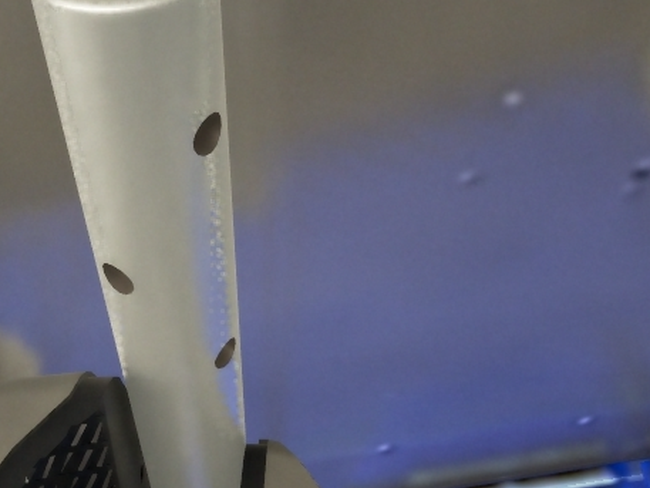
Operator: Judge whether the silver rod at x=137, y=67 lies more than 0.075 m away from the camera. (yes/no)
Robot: No.
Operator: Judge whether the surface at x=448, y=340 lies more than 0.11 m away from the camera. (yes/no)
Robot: Yes.
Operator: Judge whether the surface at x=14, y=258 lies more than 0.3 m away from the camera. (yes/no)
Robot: No.
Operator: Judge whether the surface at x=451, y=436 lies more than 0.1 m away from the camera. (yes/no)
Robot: Yes.
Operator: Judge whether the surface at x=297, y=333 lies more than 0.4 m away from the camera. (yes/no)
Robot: No.
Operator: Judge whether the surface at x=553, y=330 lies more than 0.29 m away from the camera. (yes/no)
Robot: No.
